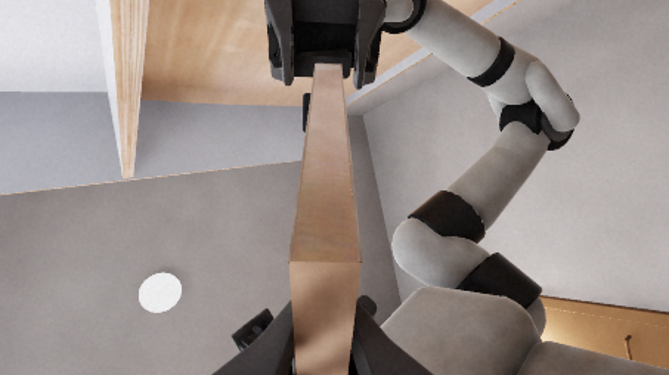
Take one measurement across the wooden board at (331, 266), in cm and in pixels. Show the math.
Real size ≈ 1.5 cm
Edge pixels: (289, 266), (359, 266)
Size in pixels = 359 − 289 = 70 px
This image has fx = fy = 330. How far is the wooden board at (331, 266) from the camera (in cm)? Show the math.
Depth = focal length × real size ÷ size in pixels = 330 × 1.5 ÷ 70 = 7.1 cm
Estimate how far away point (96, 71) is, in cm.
126.3
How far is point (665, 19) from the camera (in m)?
1.319
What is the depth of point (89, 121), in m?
1.401
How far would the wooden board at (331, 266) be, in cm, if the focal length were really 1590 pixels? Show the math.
Depth = focal length × real size ÷ size in pixels = 1590 × 1.5 ÷ 70 = 34.1 cm
